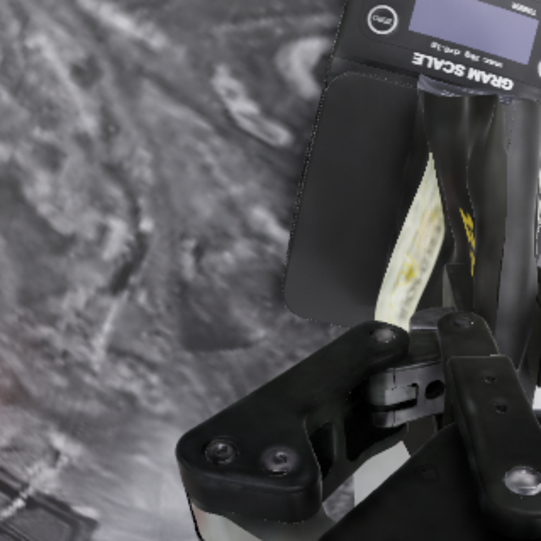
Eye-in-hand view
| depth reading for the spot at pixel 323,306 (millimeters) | 281 |
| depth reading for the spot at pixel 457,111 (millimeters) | 143 |
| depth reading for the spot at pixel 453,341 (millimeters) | 108 |
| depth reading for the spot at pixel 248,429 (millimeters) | 88 |
